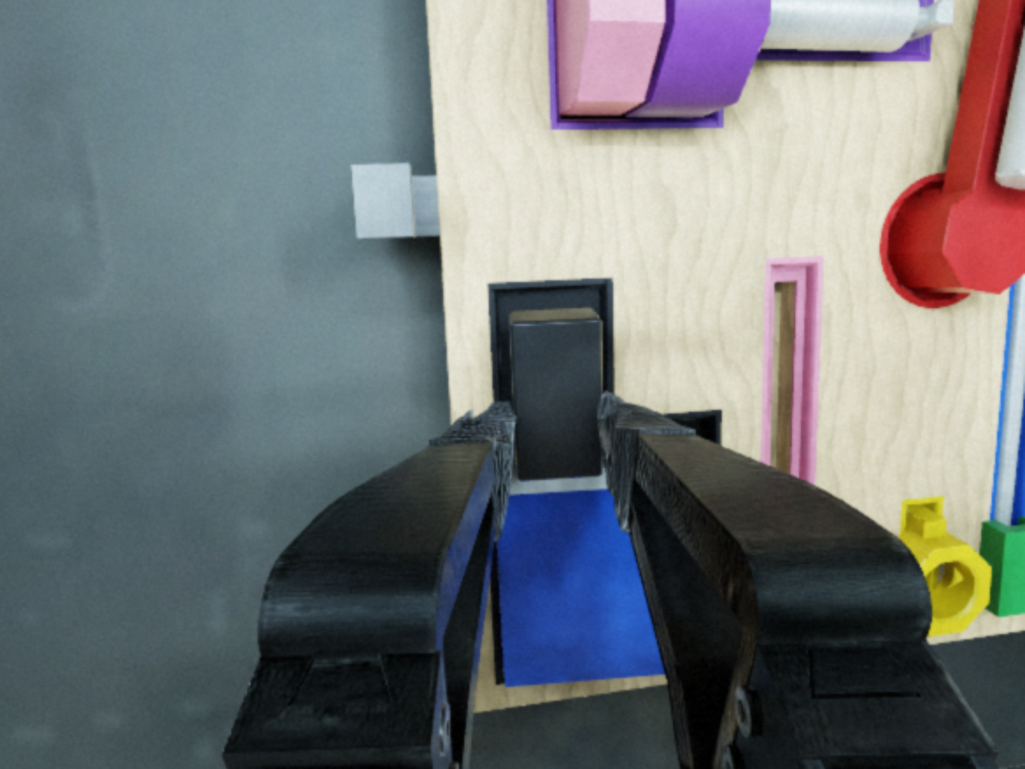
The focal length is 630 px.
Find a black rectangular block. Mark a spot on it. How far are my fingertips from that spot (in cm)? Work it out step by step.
Where the fingertips would meet: pixel (554, 412), depth ≈ 14.8 cm
Black rectangular block: pixel (561, 428), depth ≈ 14.2 cm
Forward = object depth − fingertip depth = 14.2 − 14.8 = -0.6 cm
Right of the fingertips ≈ 0.2 cm
Down from the fingertips ≈ 0.3 cm
Total distance = √(forward² + right² + down²) = √((-0.6)² + 0.2² + 0.3²) = 0.7 cm
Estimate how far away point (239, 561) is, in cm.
17.5
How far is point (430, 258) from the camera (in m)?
0.171
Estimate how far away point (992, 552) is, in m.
0.183
